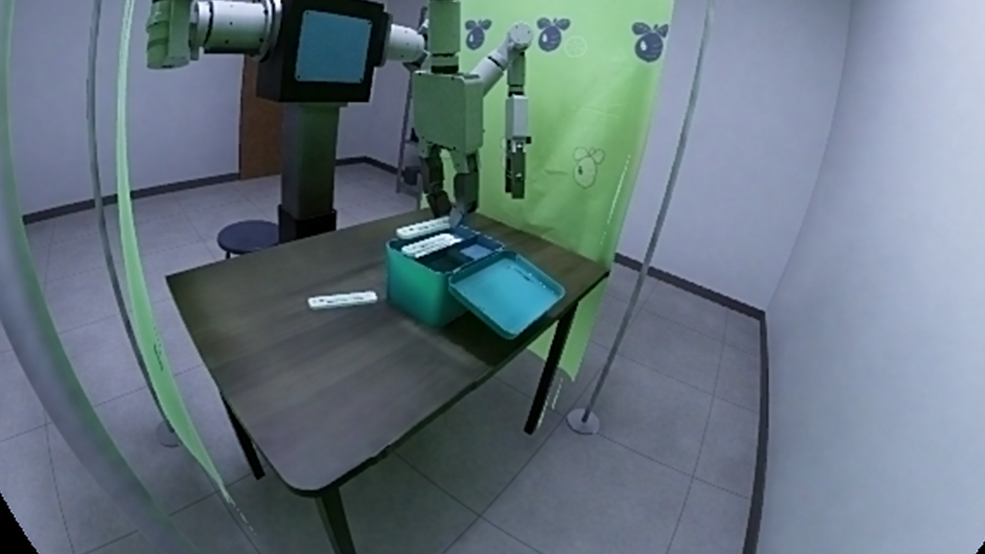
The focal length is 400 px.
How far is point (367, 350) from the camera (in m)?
0.637
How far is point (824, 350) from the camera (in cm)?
115.9
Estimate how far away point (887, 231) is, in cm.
92.8
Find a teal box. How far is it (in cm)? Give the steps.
Position in the image: (502, 274)
Endpoints: (386, 288), (562, 296)
Span in the image = sqrt((562 - 386)**2 + (296 - 288)**2) = 176 px
Actual span ~ 36.2 cm
Depth = focal length * actual span / span in the image = 400 * 36.2 / 176 = 82.3 cm
